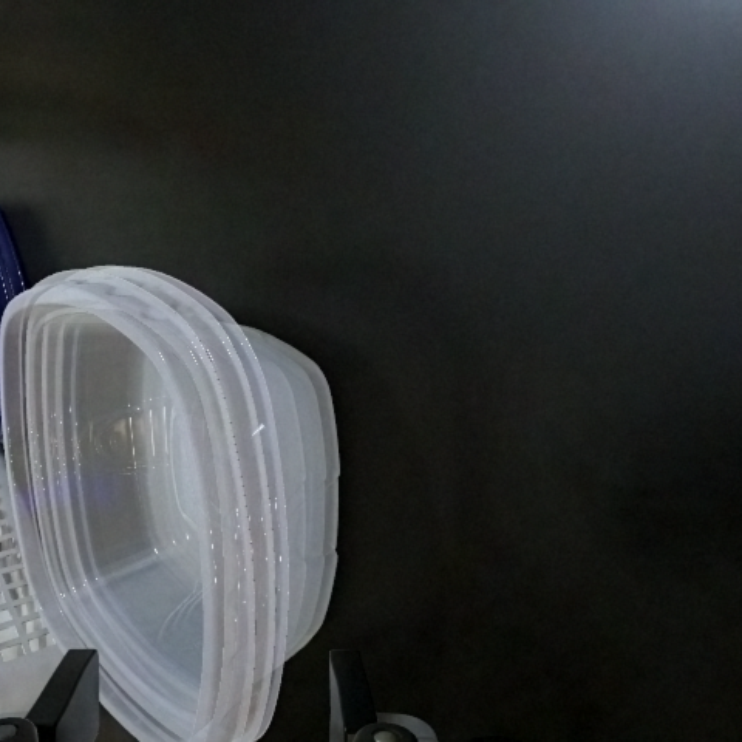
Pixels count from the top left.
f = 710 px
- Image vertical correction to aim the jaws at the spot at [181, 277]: Up
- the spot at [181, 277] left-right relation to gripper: Left
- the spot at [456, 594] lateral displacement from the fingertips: Right 73 mm
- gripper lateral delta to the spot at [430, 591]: Right 67 mm
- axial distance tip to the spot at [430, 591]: 61 mm
